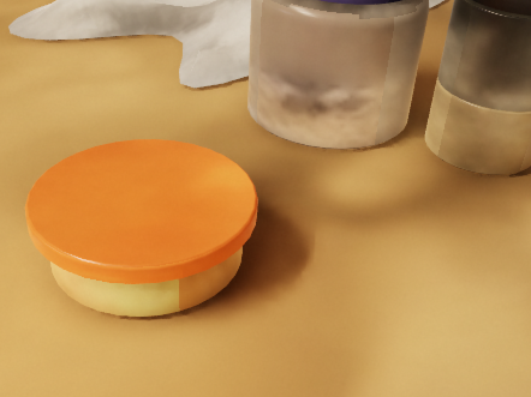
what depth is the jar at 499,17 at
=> 10.5 in
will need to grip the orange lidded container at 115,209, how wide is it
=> 2.8 in
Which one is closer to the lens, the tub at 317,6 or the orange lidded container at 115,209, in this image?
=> The orange lidded container
